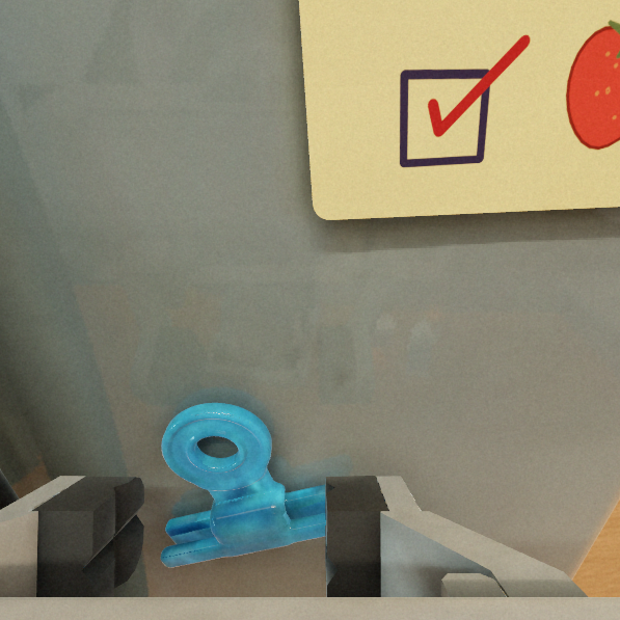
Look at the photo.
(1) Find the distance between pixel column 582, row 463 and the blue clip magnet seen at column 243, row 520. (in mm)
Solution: roughly 86 millimeters
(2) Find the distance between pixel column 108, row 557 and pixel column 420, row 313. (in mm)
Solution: roughly 69 millimeters
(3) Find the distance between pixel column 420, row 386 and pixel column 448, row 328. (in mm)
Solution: roughly 15 millimeters
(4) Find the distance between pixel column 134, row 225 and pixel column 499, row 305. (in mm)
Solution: roughly 67 millimeters
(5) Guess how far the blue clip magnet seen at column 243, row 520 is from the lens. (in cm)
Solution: roughly 9.0 centimeters
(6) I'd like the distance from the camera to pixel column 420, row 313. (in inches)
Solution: roughly 2.9 inches
